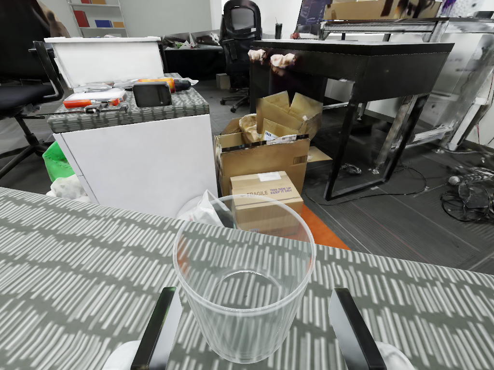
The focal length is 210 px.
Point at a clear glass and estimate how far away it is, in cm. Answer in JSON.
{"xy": [235, 259], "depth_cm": 19.3}
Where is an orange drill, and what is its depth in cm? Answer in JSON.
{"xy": [153, 88], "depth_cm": 67.0}
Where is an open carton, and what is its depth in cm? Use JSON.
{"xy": [262, 151], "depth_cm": 98.4}
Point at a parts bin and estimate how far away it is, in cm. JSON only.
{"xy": [78, 59], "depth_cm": 85.2}
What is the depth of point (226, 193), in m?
1.067
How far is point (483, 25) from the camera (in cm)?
105.2
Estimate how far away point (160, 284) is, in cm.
19.0
